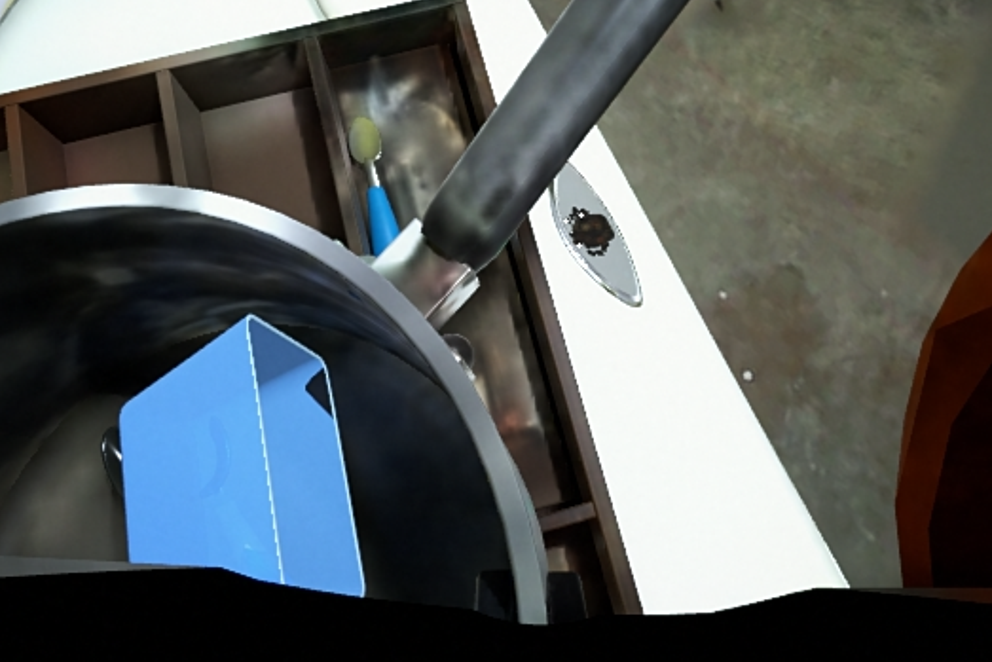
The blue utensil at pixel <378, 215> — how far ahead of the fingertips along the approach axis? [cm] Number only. 22.4
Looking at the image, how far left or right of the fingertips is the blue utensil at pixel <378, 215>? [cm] left: 6.1
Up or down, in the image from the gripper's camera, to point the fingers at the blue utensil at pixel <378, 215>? up
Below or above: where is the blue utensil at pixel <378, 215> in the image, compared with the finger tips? above
